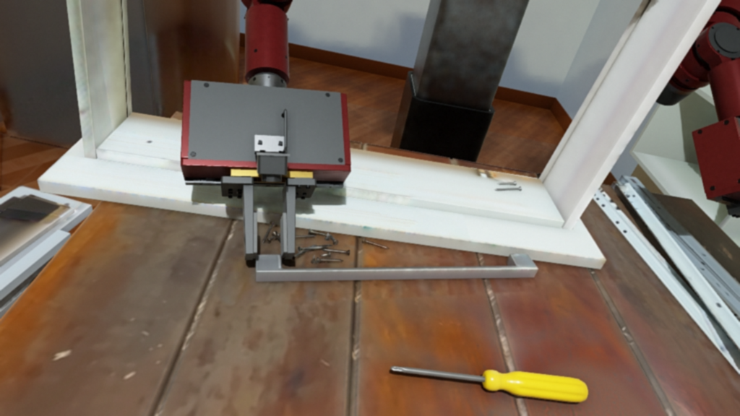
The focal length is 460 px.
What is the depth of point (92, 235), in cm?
41.2
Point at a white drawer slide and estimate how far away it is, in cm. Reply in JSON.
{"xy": [727, 315], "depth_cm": 45.5}
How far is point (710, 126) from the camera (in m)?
0.515
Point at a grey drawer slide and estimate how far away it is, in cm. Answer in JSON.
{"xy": [662, 214], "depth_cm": 62.6}
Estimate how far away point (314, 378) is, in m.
0.339
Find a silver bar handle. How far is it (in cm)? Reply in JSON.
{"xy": [264, 264], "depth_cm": 40.4}
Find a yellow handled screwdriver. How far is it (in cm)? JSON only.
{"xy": [566, 389], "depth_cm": 35.1}
